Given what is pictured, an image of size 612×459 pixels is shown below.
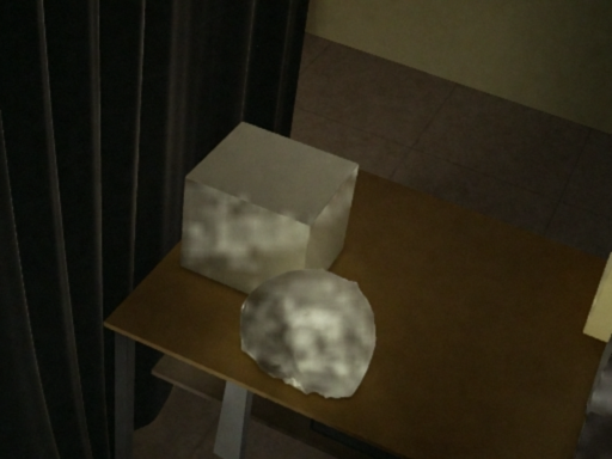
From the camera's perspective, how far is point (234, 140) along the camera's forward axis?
6.623 ft

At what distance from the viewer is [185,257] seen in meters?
2.024

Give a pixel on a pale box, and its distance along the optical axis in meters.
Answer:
[232, 216], 1.906 meters

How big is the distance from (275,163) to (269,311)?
1.132 ft

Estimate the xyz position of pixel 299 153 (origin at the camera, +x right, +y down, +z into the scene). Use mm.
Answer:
(-13, -154, 2011)

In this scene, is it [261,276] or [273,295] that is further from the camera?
[261,276]

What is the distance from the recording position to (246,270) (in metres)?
1.969

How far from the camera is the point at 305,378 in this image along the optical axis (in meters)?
1.800

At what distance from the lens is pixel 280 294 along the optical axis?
1761mm

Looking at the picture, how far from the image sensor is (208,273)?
6.629 ft

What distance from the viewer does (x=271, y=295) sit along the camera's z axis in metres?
1.771

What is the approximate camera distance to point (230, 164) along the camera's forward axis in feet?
6.407

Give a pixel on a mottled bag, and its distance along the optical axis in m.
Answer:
(337, 338), 1.729 m

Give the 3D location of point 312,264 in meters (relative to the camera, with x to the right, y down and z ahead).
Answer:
(0.013, 0.070, 1.952)

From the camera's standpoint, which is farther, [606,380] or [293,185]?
[293,185]

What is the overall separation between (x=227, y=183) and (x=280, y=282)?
0.248 m

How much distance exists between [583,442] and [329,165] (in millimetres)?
716

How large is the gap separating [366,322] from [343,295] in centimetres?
6.4
